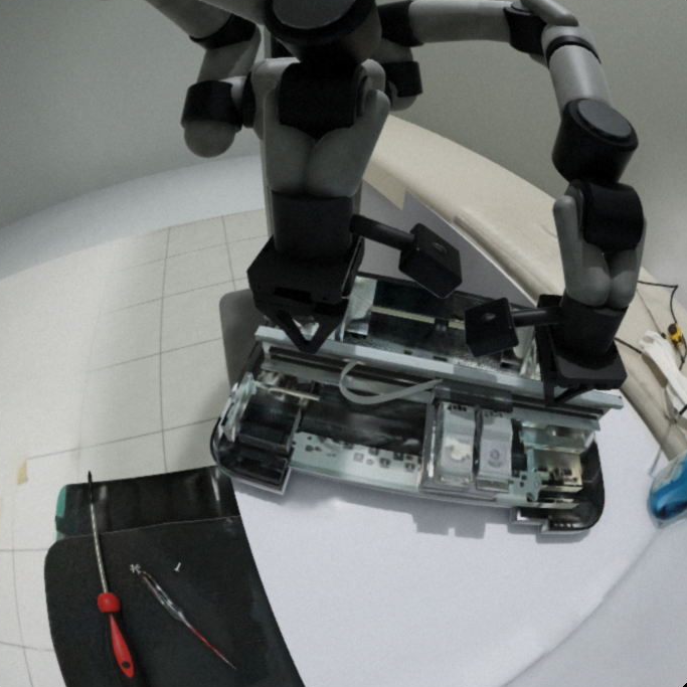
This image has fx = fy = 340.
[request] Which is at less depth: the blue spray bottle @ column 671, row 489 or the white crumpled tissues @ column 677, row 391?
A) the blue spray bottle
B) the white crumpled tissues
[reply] A) the blue spray bottle
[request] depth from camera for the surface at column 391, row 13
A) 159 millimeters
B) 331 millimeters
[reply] B) 331 millimeters
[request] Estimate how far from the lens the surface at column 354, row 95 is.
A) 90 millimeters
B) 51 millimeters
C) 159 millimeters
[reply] C) 159 millimeters
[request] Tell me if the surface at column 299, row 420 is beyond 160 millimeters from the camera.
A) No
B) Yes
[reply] B) Yes
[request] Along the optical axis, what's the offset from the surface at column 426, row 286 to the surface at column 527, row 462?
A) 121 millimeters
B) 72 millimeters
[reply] A) 121 millimeters
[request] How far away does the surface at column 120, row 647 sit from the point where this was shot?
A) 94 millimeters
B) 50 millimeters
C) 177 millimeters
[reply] C) 177 millimeters
